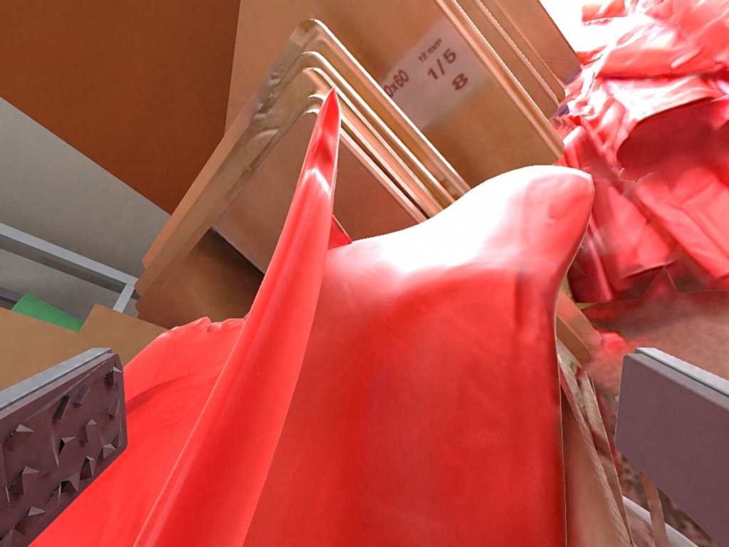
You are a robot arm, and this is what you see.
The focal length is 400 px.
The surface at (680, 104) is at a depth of 46.5 cm.
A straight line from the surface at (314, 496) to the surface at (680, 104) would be 57.8 cm long.
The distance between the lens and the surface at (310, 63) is 44.3 cm.
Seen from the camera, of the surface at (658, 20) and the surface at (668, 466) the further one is the surface at (658, 20).
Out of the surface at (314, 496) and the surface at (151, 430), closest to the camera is the surface at (314, 496).
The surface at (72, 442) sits 6.2 cm from the camera.
